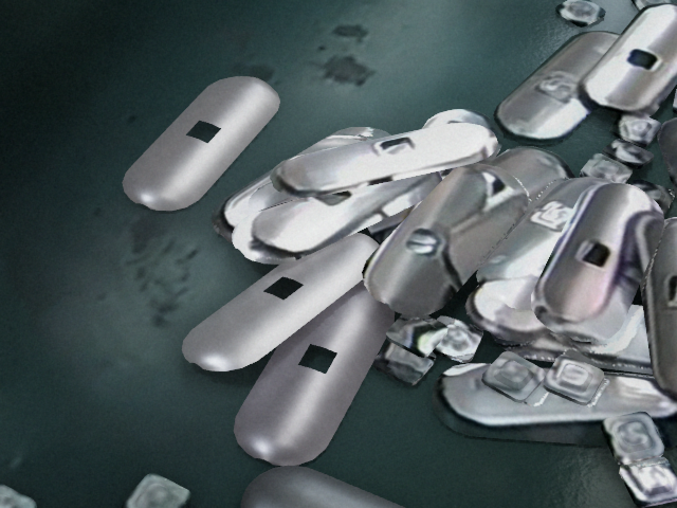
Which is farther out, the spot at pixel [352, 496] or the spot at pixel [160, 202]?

spot at pixel [160, 202]

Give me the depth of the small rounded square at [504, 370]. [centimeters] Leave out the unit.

31.7

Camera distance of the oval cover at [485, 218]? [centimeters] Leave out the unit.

34.7

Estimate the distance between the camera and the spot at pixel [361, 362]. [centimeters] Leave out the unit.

32.3

